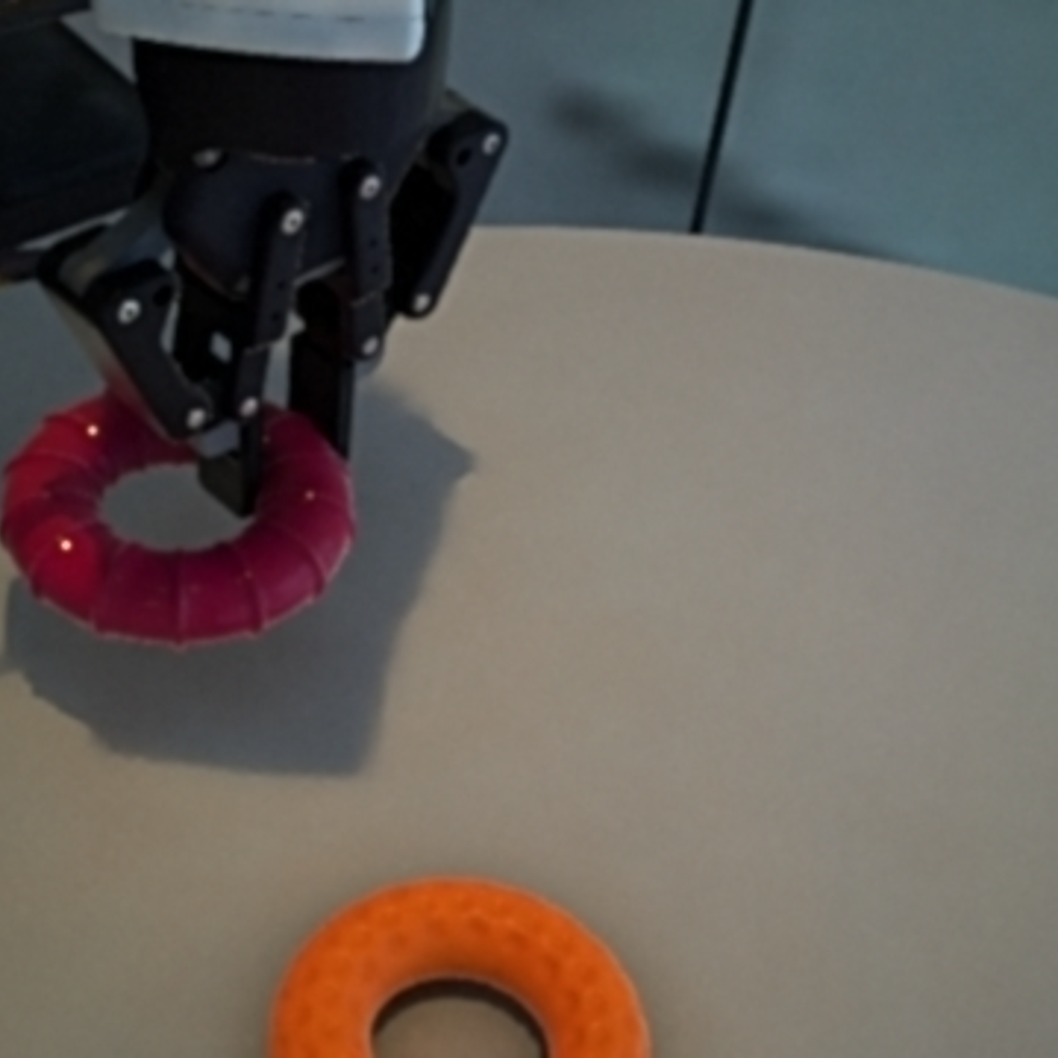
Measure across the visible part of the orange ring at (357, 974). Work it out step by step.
True span ≈ 7.8 cm
Edge pixels: (288, 968), (620, 968)
Span in the image = 620 - 288 = 332 px
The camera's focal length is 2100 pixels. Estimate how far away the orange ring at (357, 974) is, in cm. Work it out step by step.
Depth = focal length × true span / span in the image = 2100 × 7.8 / 332 = 49.3 cm
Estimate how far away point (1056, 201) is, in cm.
161.9
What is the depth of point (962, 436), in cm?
68.6
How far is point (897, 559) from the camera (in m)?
0.641
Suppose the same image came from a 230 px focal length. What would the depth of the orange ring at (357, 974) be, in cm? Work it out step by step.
Depth = focal length × true span / span in the image = 230 × 7.8 / 332 = 5.4 cm
